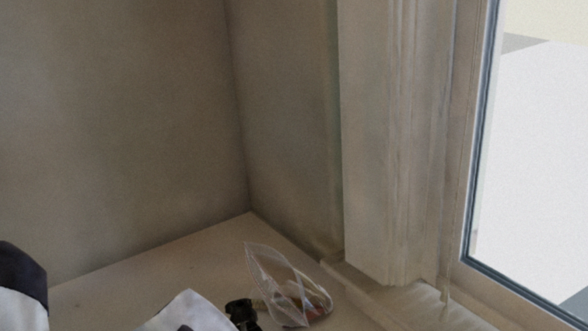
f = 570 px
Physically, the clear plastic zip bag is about 0.142 m in length.
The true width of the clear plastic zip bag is 0.071 m.
